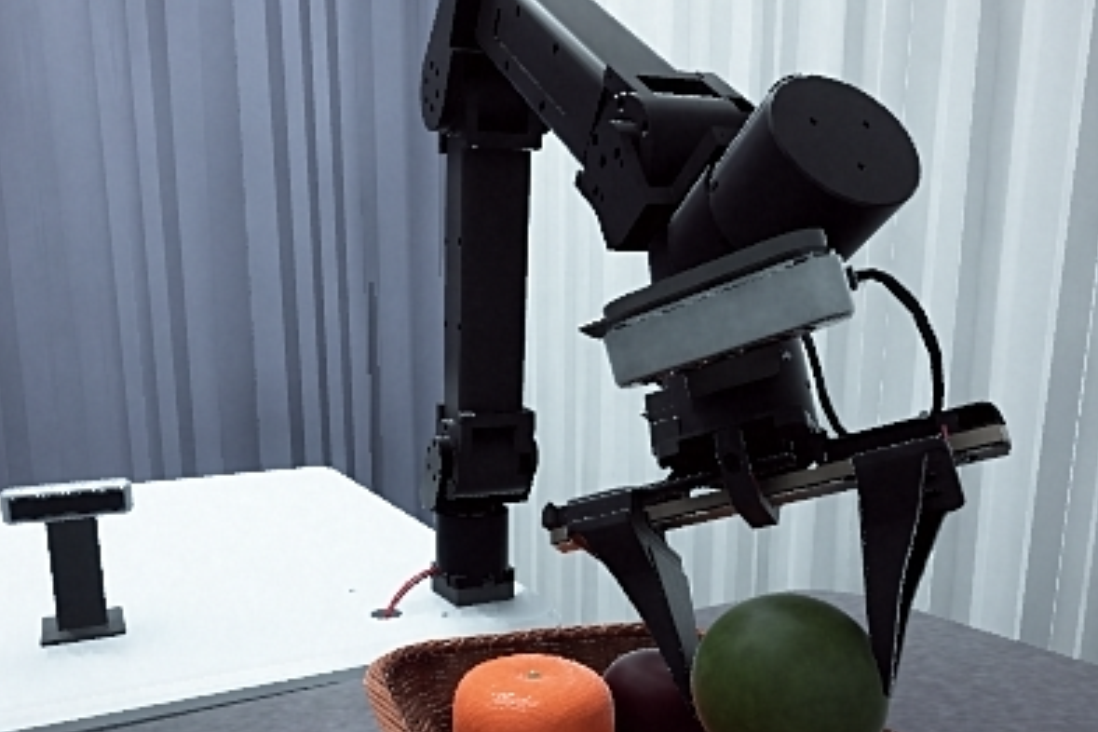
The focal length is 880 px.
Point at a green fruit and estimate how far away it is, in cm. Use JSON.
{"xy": [775, 697], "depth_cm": 28.7}
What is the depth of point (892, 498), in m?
0.296
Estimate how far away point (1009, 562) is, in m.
1.384
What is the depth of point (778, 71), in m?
1.682
